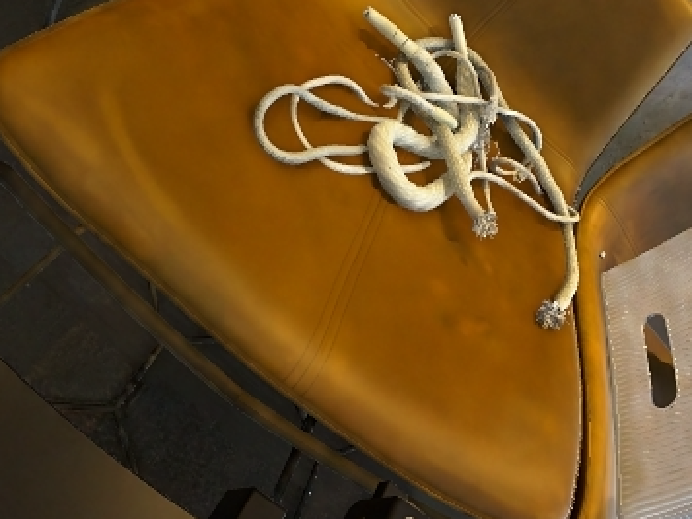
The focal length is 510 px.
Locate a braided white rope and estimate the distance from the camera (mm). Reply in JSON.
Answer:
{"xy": [488, 228], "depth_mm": 380}

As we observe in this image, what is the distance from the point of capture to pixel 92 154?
0.21 meters

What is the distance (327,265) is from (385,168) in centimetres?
10.0

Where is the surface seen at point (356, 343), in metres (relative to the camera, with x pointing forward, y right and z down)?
(0.289, 0.007, 0.048)

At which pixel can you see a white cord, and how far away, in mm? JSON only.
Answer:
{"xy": [263, 103], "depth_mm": 303}

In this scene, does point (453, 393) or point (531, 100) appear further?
point (531, 100)

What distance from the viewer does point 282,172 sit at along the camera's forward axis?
12.32 inches

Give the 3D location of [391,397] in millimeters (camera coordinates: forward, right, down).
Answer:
(285, 27, 79)

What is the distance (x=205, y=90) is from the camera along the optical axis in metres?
0.28

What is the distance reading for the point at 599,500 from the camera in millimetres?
316

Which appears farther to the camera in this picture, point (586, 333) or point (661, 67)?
point (661, 67)

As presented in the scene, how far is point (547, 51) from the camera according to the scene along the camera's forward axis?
19.57 inches

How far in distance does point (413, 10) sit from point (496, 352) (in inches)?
14.13

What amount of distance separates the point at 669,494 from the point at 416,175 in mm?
338

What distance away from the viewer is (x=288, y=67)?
1.168 feet

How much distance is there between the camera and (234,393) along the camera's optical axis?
1.020ft

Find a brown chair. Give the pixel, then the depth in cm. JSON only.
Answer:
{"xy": [300, 273], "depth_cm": 28.6}

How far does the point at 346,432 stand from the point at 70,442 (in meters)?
0.17

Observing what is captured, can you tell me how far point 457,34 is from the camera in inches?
19.05

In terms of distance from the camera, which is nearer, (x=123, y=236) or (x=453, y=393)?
(x=123, y=236)
